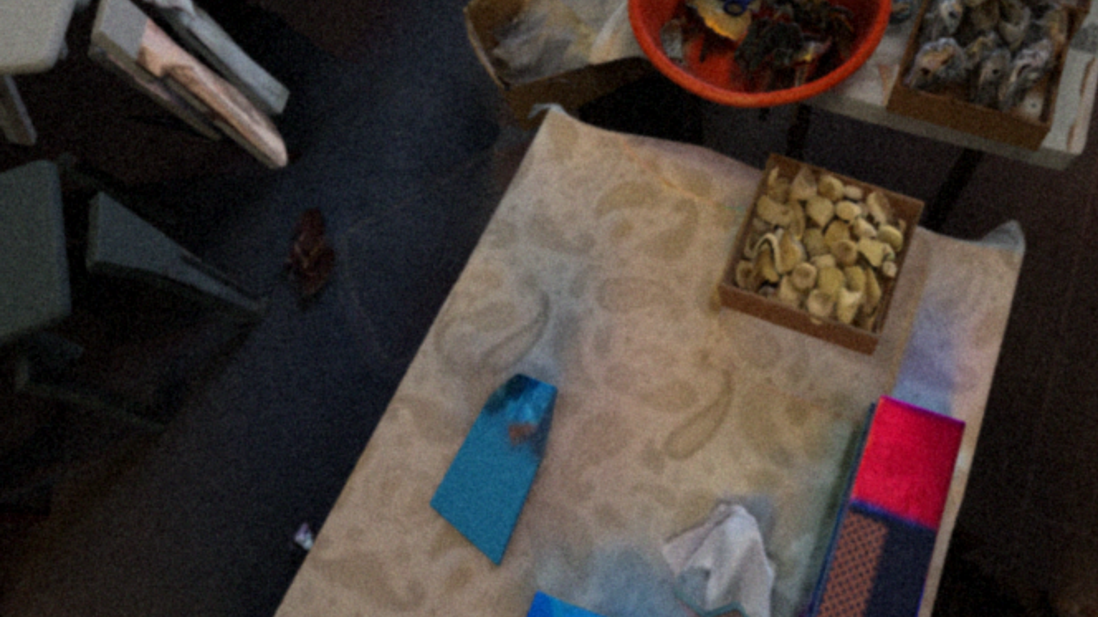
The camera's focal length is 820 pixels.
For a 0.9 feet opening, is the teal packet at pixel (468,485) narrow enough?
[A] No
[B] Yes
[B]
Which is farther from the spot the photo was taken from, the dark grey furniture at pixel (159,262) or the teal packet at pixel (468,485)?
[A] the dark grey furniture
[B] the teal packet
[A]
